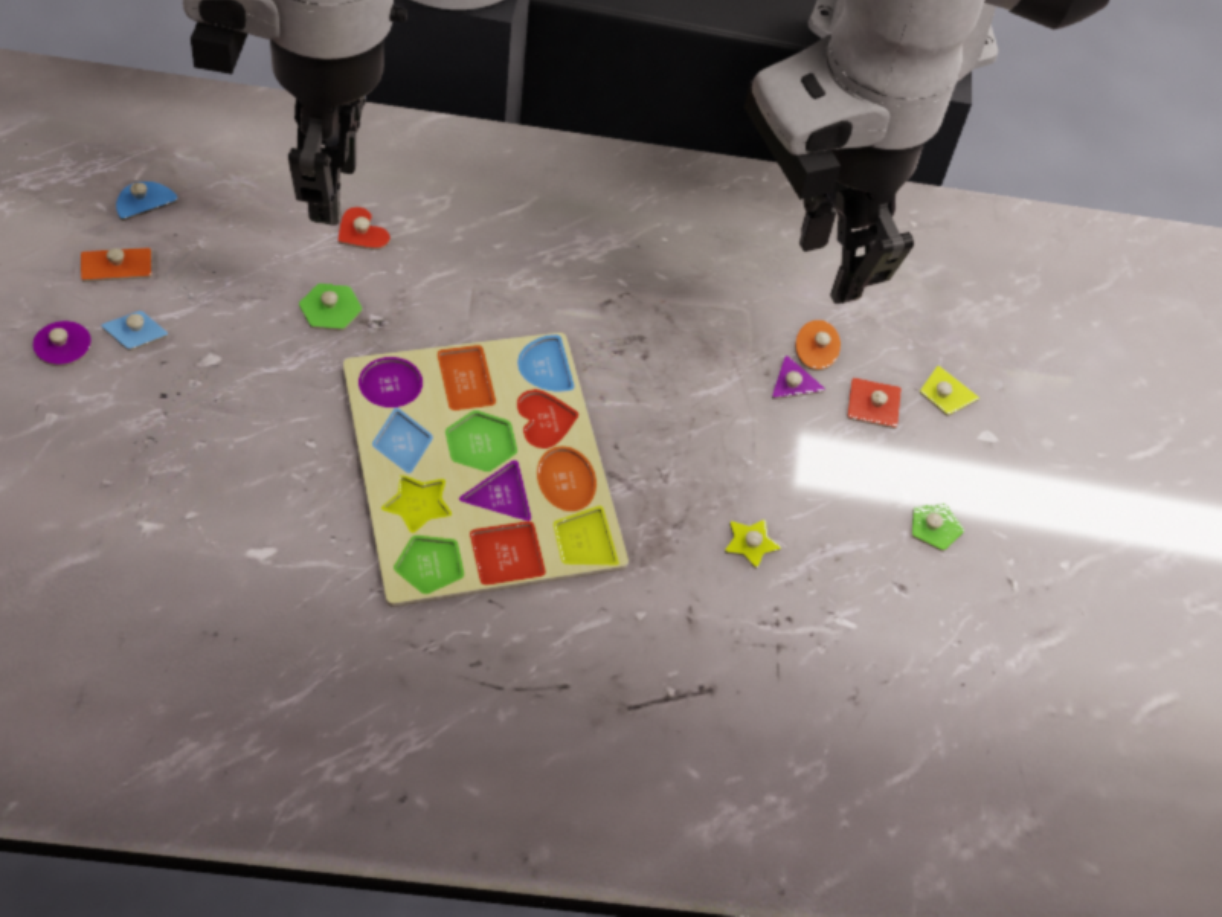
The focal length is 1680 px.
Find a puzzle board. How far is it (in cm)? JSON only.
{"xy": [482, 470], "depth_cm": 127.8}
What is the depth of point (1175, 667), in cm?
127.6
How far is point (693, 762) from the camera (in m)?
1.173
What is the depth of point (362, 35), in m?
1.090
